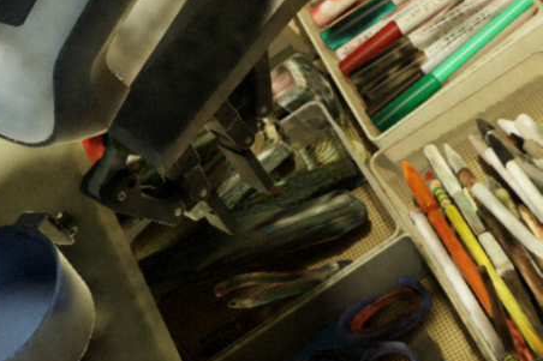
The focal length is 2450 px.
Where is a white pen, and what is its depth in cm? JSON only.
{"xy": [485, 329], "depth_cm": 152.0}
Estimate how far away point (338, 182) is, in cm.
168.8
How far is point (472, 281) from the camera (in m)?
1.546
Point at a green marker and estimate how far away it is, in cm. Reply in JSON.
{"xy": [452, 66], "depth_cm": 166.3}
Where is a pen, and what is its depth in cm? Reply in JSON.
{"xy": [515, 169], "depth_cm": 157.1}
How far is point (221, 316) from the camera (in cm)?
169.4
